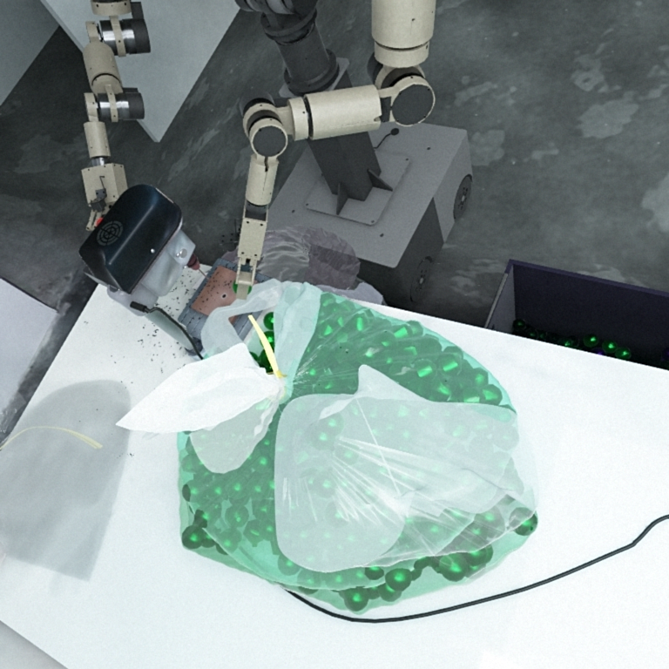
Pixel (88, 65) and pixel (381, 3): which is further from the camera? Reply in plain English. Depth comparison of pixel (88, 65) and pixel (381, 3): the farther is pixel (88, 65).
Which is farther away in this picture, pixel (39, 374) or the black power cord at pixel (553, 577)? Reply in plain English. Between pixel (39, 374) and the black power cord at pixel (553, 577), the object deeper in the scene is pixel (39, 374).
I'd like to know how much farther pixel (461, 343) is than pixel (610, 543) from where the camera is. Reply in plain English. The difference in camera distance, pixel (461, 343) minus pixel (610, 543), is 7.7 inches.
